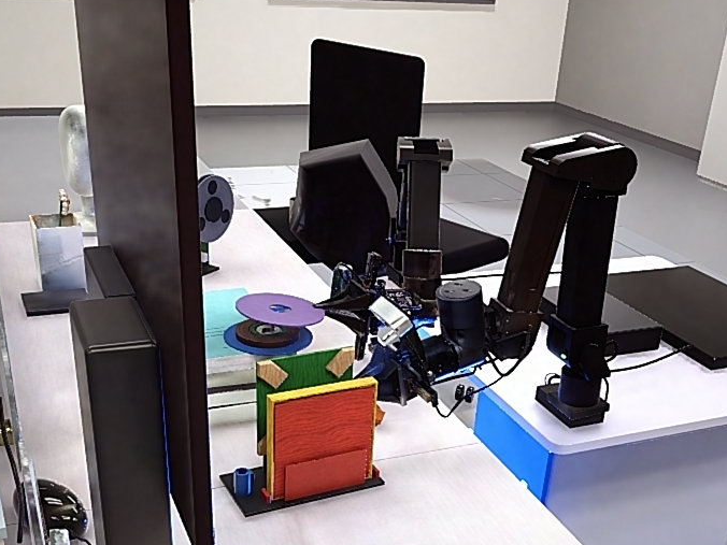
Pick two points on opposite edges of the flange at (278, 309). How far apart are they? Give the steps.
Real span ≈ 12.9 cm
Edge pixels: (235, 305), (324, 314)
Span in pixels = √((324 − 235)² + (314 − 305)²) = 89 px
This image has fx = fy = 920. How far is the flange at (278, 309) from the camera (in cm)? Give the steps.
Depth = focal length × real span ÷ span in pixels = 920 × 12.9 ÷ 89 = 133.3 cm
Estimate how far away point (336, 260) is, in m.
2.391
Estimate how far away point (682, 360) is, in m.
1.615
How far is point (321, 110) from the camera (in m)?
2.778
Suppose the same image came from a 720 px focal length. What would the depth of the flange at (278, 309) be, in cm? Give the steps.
Depth = focal length × real span ÷ span in pixels = 720 × 12.9 ÷ 89 = 104.4 cm
